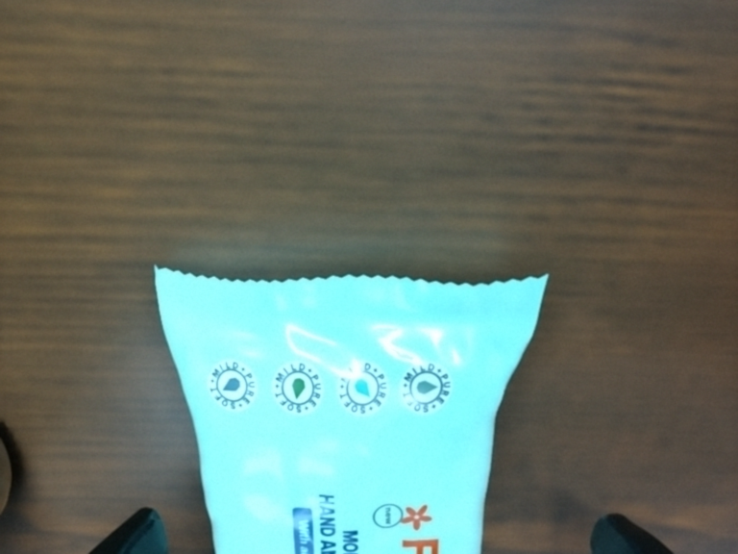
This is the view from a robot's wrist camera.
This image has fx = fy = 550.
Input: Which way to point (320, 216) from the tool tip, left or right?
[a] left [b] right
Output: a
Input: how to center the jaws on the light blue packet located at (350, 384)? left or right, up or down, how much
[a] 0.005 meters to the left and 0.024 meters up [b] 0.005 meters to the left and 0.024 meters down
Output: a
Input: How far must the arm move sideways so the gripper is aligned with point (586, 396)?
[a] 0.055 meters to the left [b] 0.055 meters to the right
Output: b
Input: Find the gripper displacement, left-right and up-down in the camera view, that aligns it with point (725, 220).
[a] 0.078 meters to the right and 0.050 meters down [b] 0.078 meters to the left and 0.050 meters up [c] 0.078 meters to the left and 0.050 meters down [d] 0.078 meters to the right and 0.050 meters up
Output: d
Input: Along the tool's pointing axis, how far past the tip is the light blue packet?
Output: 0.015 meters.
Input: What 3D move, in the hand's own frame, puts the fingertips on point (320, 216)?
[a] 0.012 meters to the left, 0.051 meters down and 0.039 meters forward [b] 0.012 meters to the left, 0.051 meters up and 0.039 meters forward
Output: b
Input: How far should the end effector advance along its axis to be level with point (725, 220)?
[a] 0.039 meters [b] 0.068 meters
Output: a
